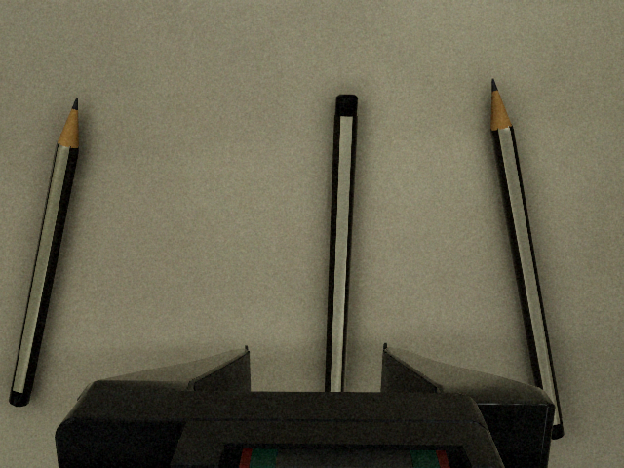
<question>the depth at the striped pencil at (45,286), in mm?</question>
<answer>229 mm.</answer>
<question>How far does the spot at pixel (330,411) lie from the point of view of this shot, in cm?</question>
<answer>10.1 cm.</answer>
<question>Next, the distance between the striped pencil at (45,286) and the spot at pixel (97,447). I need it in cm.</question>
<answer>14.3 cm.</answer>
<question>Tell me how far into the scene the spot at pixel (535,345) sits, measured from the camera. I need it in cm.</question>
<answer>23.2 cm.</answer>
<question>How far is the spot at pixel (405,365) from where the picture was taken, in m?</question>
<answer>0.144 m.</answer>
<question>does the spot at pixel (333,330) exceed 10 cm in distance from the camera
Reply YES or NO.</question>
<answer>YES.</answer>
